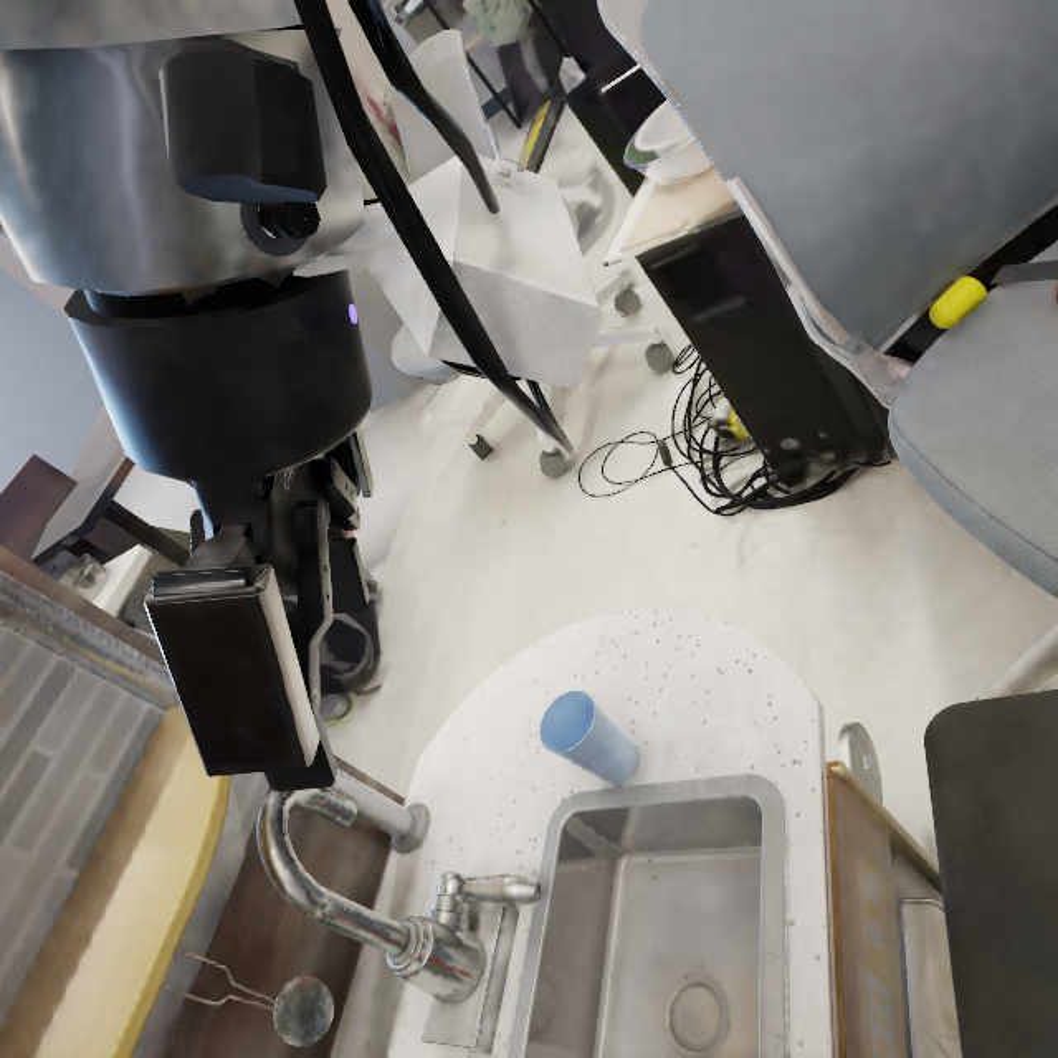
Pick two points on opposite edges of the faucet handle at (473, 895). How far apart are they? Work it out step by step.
Actual span ≈ 7.3 cm
Opposite edges: (436, 894), (540, 897)
Span in the image = √((540 - 436)² + (897 - 894)²) = 104 px
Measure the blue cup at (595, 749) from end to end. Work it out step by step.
Actual span ≈ 7.7 cm
Opposite edges: (550, 704), (626, 780)
Span in the image = √((626 - 550)² + (780 - 704)²) = 107 px
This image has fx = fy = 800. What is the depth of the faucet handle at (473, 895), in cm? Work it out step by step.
Depth = focal length × actual span / span in the image = 800 × 7.3 / 104 = 56.2 cm
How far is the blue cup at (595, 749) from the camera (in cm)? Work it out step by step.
Depth = focal length × actual span / span in the image = 800 × 7.7 / 107 = 57.6 cm
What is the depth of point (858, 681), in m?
1.133
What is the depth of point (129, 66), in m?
0.153
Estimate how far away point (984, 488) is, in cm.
65.6
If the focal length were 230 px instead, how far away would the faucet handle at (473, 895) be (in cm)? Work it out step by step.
Depth = focal length × actual span / span in the image = 230 × 7.3 / 104 = 16.1 cm
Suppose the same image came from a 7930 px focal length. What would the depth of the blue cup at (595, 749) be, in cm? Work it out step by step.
Depth = focal length × actual span / span in the image = 7930 × 7.7 / 107 = 570.7 cm
